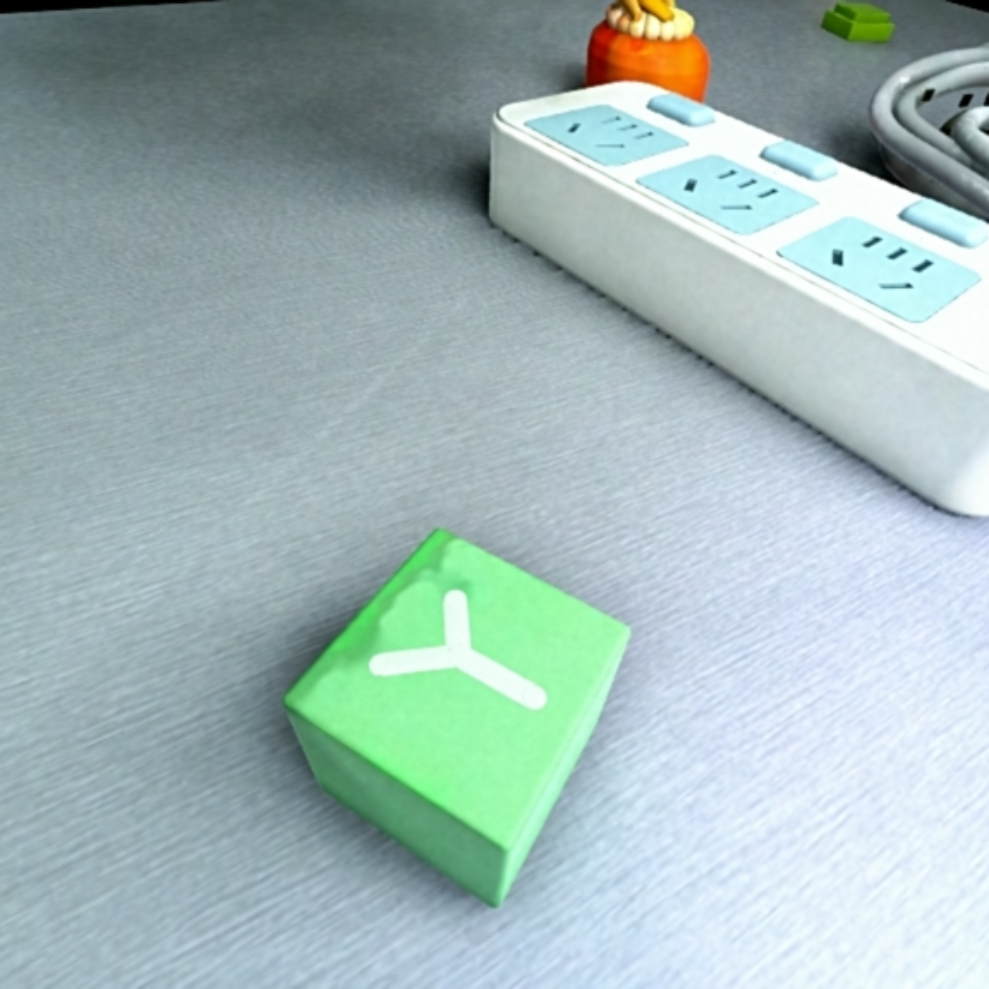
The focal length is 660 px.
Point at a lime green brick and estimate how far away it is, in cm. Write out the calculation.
Location: (854, 23)
Endpoints: (822, 19), (894, 24)
Span in pixels = sqrt((894 - 822)^2 + (24 - 19)^2) = 72 px
Physical span: about 4.4 cm
Distance = focal length * physical span / span in pixels = 660 * 4.4 / 72 = 40.3 cm
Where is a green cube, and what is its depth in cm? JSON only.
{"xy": [387, 723], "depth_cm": 6.9}
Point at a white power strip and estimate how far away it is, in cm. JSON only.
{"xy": [974, 375], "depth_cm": 12.2}
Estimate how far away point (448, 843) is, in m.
0.07
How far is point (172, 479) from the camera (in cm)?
12.5
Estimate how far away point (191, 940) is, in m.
0.08
